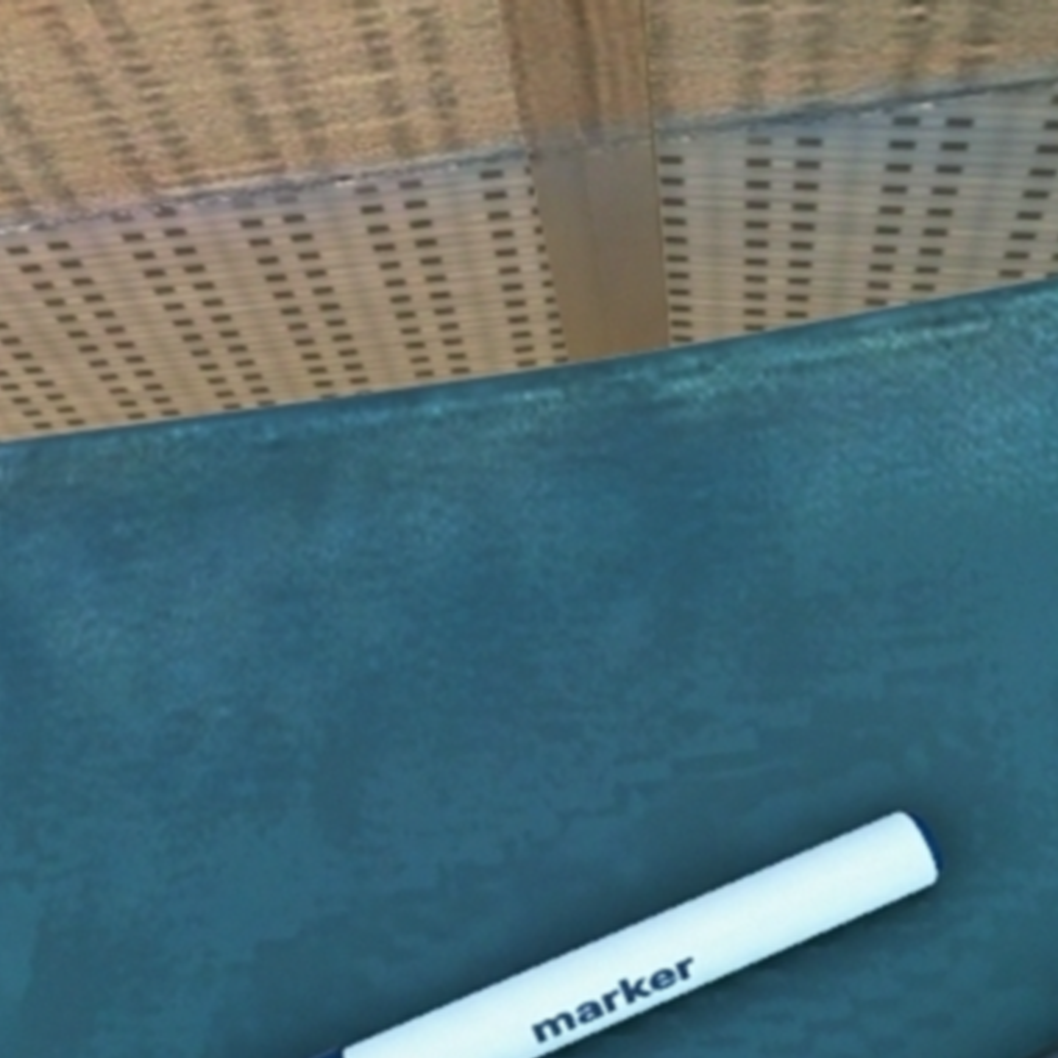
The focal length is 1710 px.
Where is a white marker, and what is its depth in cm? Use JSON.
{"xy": [856, 881], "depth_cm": 29.1}
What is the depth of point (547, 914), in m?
0.312
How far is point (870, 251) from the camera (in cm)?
84.9
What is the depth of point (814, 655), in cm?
31.9
